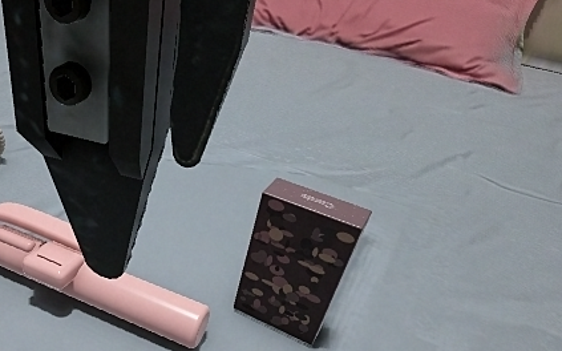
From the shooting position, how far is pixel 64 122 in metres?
0.064

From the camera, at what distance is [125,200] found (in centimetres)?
7.5

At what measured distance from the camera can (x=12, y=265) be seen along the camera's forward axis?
0.860ft

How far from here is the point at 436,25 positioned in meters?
1.083

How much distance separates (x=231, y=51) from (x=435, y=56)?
1.014 meters

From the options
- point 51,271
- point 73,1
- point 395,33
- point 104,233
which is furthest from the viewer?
point 395,33

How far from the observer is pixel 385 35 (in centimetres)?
110.9

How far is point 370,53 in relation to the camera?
3.667ft

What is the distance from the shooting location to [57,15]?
5.5 cm

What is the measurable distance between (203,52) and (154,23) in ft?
0.220

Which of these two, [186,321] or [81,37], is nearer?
[81,37]

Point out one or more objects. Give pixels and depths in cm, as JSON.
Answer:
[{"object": "dark brown spotted box", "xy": [292, 267], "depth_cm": 27.3}, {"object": "pink pillow", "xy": [395, 4], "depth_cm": 111.5}, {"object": "pink cylindrical gadget", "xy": [49, 259], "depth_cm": 24.9}]

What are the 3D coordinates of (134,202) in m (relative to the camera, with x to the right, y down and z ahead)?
(-0.025, 0.004, 0.075)

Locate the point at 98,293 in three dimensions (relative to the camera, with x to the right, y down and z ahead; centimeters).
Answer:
(-11.0, 6.9, 25.4)

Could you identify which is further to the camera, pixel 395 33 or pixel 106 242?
pixel 395 33

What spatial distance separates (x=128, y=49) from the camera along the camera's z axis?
59 mm
